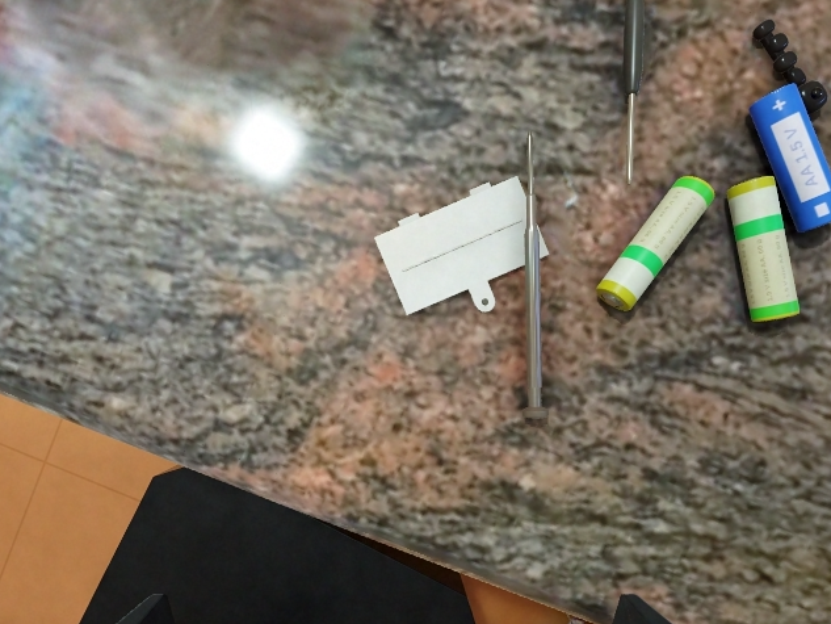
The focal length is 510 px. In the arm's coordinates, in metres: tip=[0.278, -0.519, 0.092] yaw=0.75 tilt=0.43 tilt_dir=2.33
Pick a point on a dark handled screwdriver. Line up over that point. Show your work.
Dark handled screwdriver: at (634, 47)
Where the gripper would land: (394, 506)
Gap right in the image ≈ 0.087 m
Gap up in the image ≈ 0.167 m
Image right, in the arm's axes = (cos(yaw), sin(yaw)) = (cos(0.75), sin(0.75)) = (0.732, 0.682)
Image up, in the arm's axes = (-sin(yaw), cos(yaw)) = (-0.682, 0.732)
Move = gap right · image right + gap up · image up = 0.087 · (0.732, 0.682) + 0.167 · (-0.682, 0.732) = (-0.050, 0.182) m
Target = tip + move = (0.278, -0.519) + (-0.050, 0.182) = (0.228, -0.337) m
Length of the move = √((-0.050)² + 0.182²) = 0.189 m
Lined up before moving (within 0.02 m)? 0.189 ≥ 0.02, so no
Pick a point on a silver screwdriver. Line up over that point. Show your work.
Silver screwdriver: at (533, 248)
Where the gripper would land: (394, 506)
Gap right in the image ≈ 0.051 m
Gap up in the image ≈ 0.096 m
Image right, in the arm's axes = (cos(yaw), sin(yaw)) = (cos(0.75), sin(0.75)) = (0.732, 0.682)
Image up, in the arm's axes = (-sin(yaw), cos(yaw)) = (-0.682, 0.732)
Move = gap right · image right + gap up · image up = 0.051 · (0.732, 0.682) + 0.096 · (-0.682, 0.732) = (-0.028, 0.105) m
Target = tip + move = (0.278, -0.519) + (-0.028, 0.105) = (0.250, -0.414) m
Length of the move = √((-0.028)² + 0.105²) = 0.109 m
Lined up before moving (within 0.02 m)? 0.109 ≥ 0.02, so no
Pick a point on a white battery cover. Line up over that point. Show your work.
White battery cover: at (492, 242)
Where the gripper would land: (394, 506)
Gap right in the image ≈ 0.037 m
Gap up in the image ≈ 0.100 m
Image right, in the arm's axes = (cos(yaw), sin(yaw)) = (cos(0.75), sin(0.75)) = (0.732, 0.682)
Image up, in the arm's axes = (-sin(yaw), cos(yaw)) = (-0.682, 0.732)
Move = gap right · image right + gap up · image up = 0.037 · (0.732, 0.682) + 0.100 · (-0.682, 0.732) = (-0.041, 0.098) m
Target = tip + move = (0.278, -0.519) + (-0.041, 0.098) = (0.237, -0.421) m
Length of the move = √((-0.041)² + 0.098²) = 0.106 m
Lined up before moving (within 0.02 m)? 0.106 ≥ 0.02, so no
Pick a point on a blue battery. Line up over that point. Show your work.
Blue battery: at (785, 112)
Where the gripper would land: (394, 506)
Gap right in the image ≈ 0.135 m
Gap up in the image ≈ 0.141 m
Image right, in the arm's axes = (cos(yaw), sin(yaw)) = (cos(0.75), sin(0.75)) = (0.732, 0.682)
Image up, in the arm's axes = (-sin(yaw), cos(yaw)) = (-0.682, 0.732)
Move = gap right · image right + gap up · image up = 0.135 · (0.732, 0.682) + 0.141 · (-0.682, 0.732) = (0.003, 0.195) m
Target = tip + move = (0.278, -0.519) + (0.003, 0.195) = (0.281, -0.324) m
Length of the move = √(0.003² + 0.195²) = 0.195 m
Lined up before moving (within 0.02 m)? 0.195 ≥ 0.02, so no
